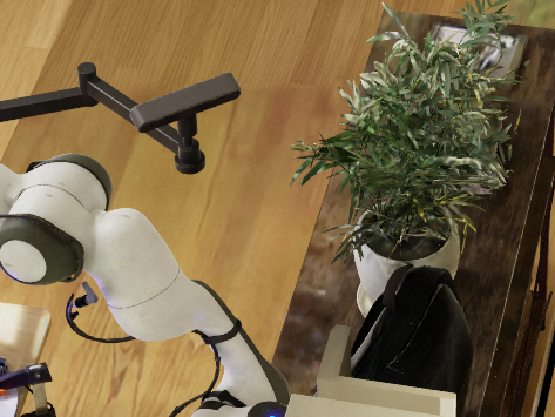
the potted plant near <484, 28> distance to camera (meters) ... 4.74
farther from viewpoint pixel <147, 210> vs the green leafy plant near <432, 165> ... pixel <147, 210>
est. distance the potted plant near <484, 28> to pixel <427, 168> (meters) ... 0.62
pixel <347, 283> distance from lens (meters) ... 4.56
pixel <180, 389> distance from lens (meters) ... 5.44
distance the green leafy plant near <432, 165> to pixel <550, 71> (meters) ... 0.76
